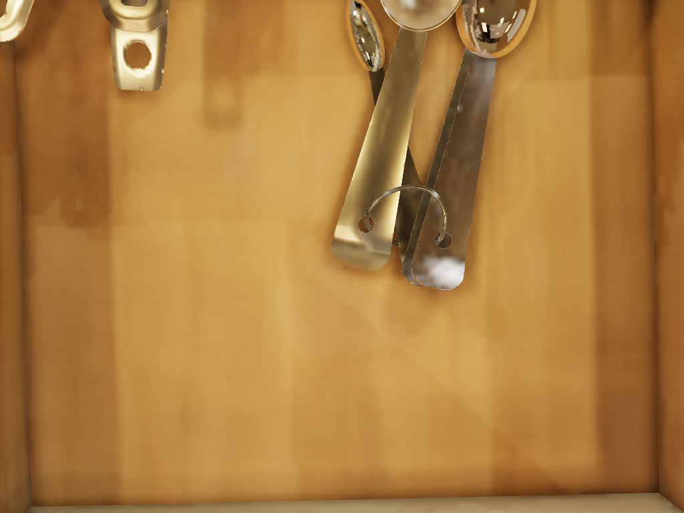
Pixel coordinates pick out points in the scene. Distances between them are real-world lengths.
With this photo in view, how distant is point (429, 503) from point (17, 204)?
0.634 feet

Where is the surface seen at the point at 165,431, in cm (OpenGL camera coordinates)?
(-6.8, -6.8, -22.6)

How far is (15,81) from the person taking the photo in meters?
0.224

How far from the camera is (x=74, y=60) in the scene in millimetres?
225

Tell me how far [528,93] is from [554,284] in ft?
0.240

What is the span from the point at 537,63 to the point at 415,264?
90 mm

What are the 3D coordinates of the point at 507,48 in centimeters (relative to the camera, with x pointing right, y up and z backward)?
(6.1, 7.6, -21.4)

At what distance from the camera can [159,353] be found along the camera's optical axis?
8.87 inches

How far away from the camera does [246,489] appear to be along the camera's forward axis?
22.5 cm

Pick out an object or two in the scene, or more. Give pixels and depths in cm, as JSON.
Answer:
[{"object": "measuring spoons", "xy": [388, 192], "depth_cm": 20.8}, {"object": "kitchenware", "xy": [158, 46], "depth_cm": 18.2}, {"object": "utensil", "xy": [153, 17], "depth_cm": 17.9}]

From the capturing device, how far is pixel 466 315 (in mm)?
222

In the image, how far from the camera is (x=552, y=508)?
0.211m

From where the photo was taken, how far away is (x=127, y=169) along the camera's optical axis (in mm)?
225

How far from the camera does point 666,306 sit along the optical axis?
0.698 ft
